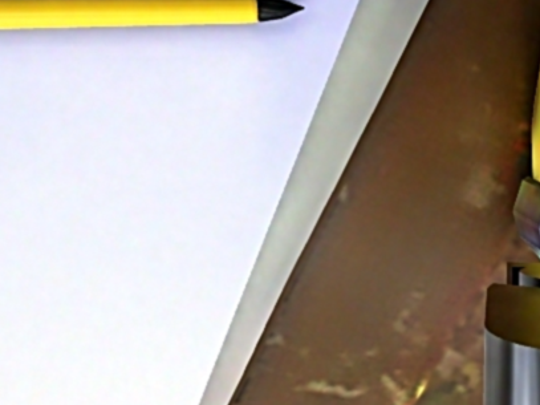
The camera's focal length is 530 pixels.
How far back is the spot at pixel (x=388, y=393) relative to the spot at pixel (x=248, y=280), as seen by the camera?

34 mm more distance.

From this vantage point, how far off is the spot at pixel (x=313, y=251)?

Somewhere near 214 mm.

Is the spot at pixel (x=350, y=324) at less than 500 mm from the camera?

yes

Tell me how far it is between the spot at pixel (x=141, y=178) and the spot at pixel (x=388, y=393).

Looks like 149 mm.

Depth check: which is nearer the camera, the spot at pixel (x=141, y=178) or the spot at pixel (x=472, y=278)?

The spot at pixel (x=141, y=178) sits closer.

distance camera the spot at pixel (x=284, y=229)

Looks like 206 mm.

